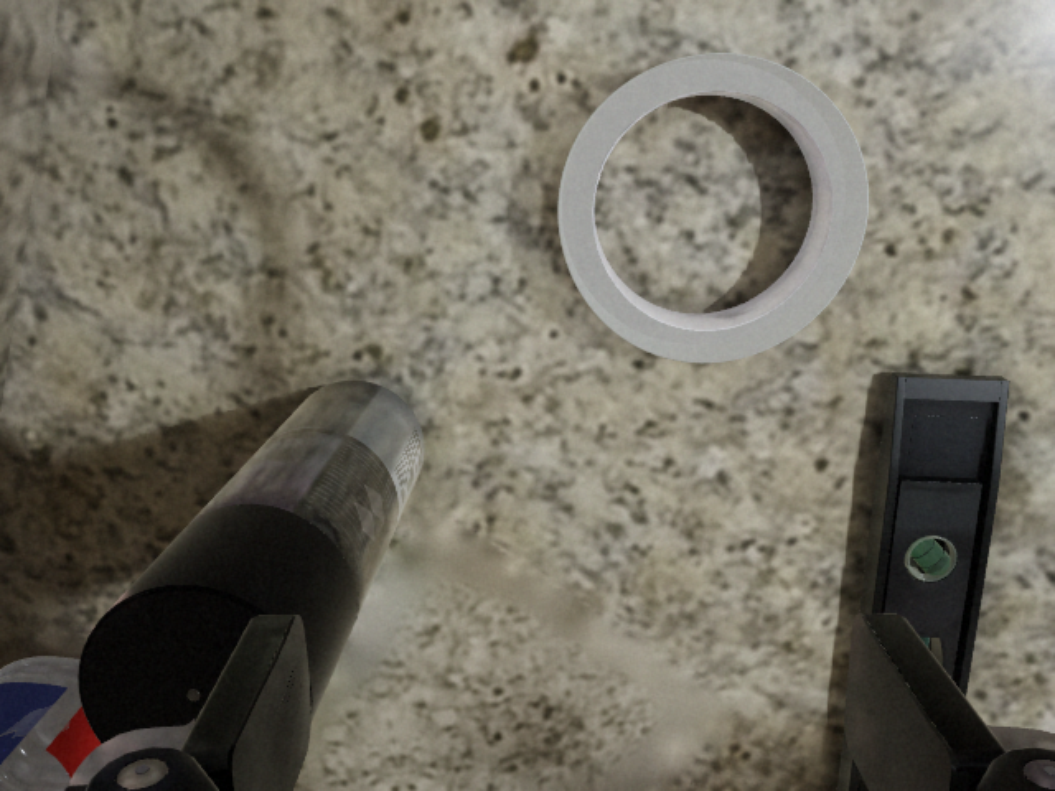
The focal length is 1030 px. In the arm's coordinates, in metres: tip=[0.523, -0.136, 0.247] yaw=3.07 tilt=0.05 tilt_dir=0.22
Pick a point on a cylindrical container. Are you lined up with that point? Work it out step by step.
Cylindrical container: pixel (373, 470)
Spot straight below the gripper: (574, 338)
Gap right in the image ≈ -0.061 m
Gap up in the image ≈ -0.025 m
Image right, in the arm's axes = (cos(yaw), sin(yaw)) = (cos(3.07), sin(3.07)) = (-0.997, 0.072)
Image up, in the arm's axes = (-sin(yaw), cos(yaw)) = (-0.072, -0.997)
Move = gap right × image right + gap up × image up = -0.061 × (-0.997, 0.072) + (-0.025) × (-0.072, -0.997) = (0.063, 0.021) m
Goal = tip + move = (0.523, -0.136) + (0.063, 0.021) = (0.586, -0.115) m
Distance to move = √(0.063² + 0.021²) = 0.066 m
Lined up (within 0.02 m)? 0.066 ≥ 0.02, so no
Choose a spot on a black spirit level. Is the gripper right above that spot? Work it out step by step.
Black spirit level: pixel (932, 473)
Spot straight below the gripper: (574, 338)
Gap right in the image ≈ 0.130 m
Gap up in the image ≈ -0.047 m
Image right, in the arm's axes = (cos(yaw), sin(yaw)) = (cos(3.07), sin(3.07)) = (-0.997, 0.072)
Image up, in the arm's axes = (-sin(yaw), cos(yaw)) = (-0.072, -0.997)
Move = gap right × image right + gap up × image up = 0.130 × (-0.997, 0.072) + (-0.047) × (-0.072, -0.997) = (-0.126, 0.056) m
Goal = tip + move = (0.523, -0.136) + (-0.126, 0.056) = (0.397, -0.080) m
Distance to move = √((-0.126)² + 0.056²) = 0.138 m
Lined up (within 0.02 m)? 0.138 ≥ 0.02, so no
